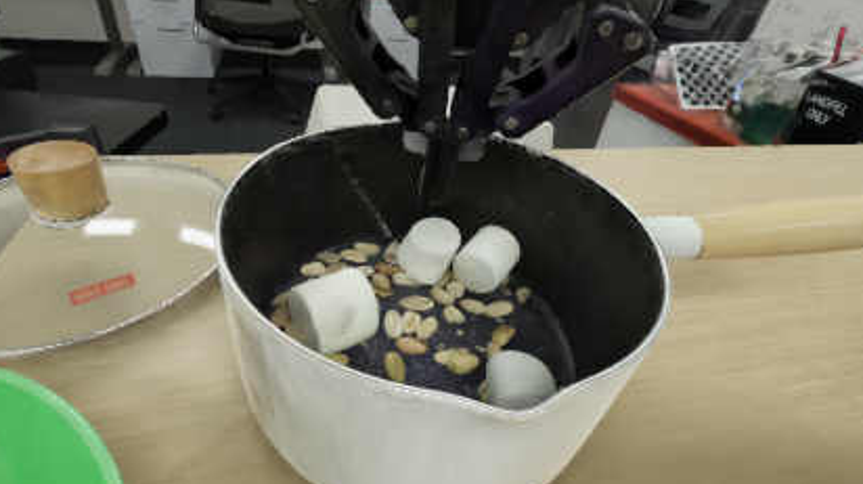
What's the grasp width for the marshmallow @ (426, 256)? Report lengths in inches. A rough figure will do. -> 1 in.
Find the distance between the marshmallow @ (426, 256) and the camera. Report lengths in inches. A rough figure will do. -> 9 in.
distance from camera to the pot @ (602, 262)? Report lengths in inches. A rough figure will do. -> 8 in.
